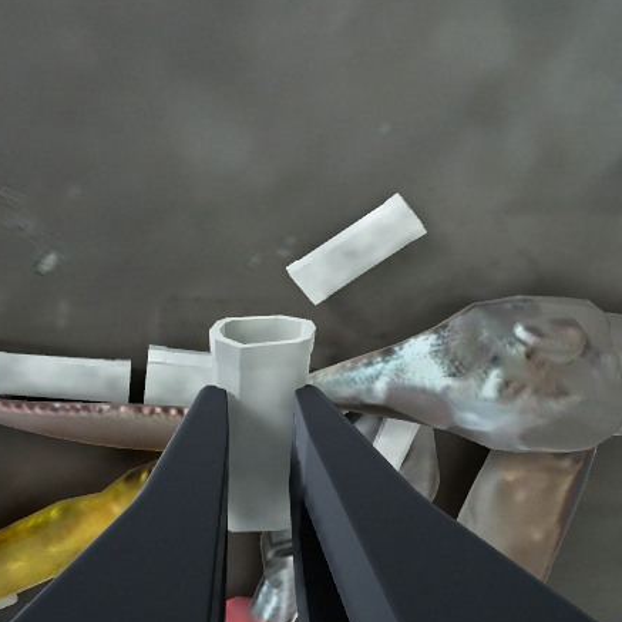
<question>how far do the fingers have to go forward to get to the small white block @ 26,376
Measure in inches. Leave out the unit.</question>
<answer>2.5</answer>
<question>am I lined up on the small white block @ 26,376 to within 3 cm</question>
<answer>Nope</answer>
